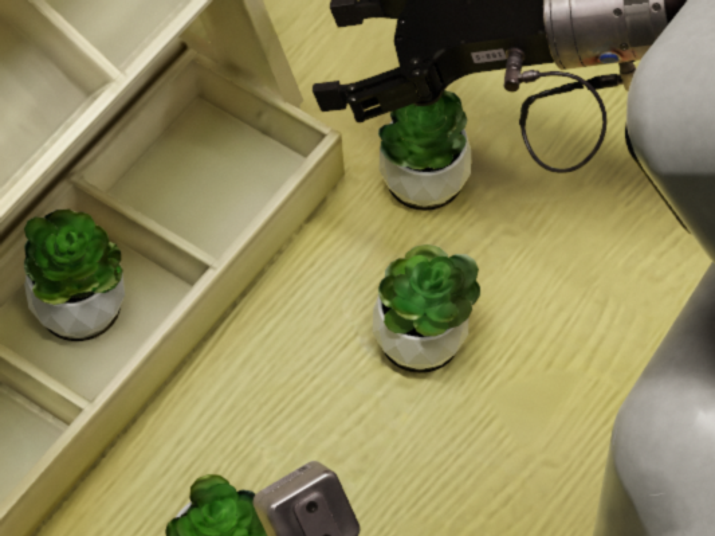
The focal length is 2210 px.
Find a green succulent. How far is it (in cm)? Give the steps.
Location: (82, 278)
Edges: (74, 211), (74, 340)
Apparent size = 340 - 211 = 129 px
Real size ≈ 8.8 cm
Depth = focal length * real size / apparent size = 2210 * 8.8 / 129 = 150.8 cm
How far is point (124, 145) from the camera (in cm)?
152.5
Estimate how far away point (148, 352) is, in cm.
141.9
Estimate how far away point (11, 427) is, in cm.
143.9
